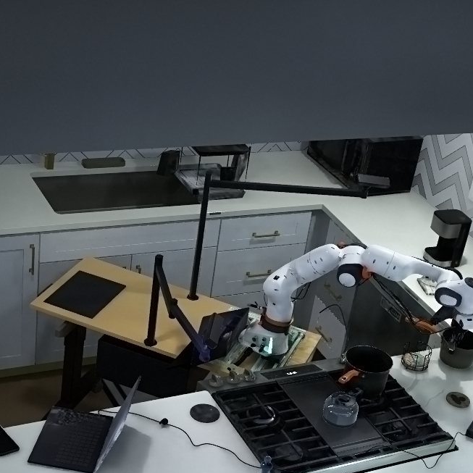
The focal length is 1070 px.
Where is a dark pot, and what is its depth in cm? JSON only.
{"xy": [359, 364], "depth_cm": 428.7}
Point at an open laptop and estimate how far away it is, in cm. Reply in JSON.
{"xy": [67, 430], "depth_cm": 372.4}
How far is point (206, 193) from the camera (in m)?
4.68
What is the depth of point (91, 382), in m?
5.28
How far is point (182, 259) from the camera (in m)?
5.41
